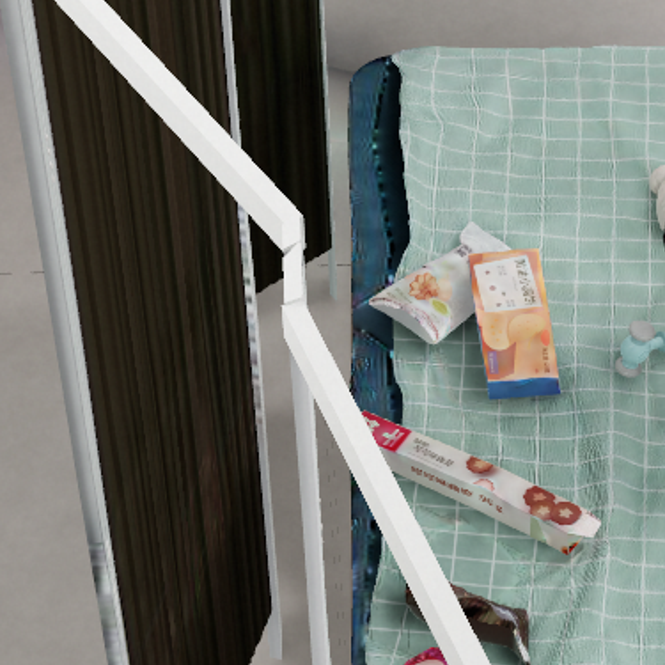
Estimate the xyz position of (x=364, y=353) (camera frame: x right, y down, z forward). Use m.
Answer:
(0.040, 0.027, 3.425)

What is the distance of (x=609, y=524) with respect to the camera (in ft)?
10.53

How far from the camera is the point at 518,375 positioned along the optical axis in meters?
3.32

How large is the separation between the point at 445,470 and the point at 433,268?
0.34 m

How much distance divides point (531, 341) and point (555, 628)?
0.41 meters

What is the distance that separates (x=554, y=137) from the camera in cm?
368.1

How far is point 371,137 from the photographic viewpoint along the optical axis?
369.8 centimetres

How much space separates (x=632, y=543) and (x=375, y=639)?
333 millimetres

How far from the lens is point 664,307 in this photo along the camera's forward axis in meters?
3.45

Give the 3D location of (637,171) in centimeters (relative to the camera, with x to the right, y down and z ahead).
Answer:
(41.0, -21.7, 362.4)

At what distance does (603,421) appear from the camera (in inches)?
130.20

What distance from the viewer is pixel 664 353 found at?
3.40m

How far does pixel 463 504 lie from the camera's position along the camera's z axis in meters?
3.25
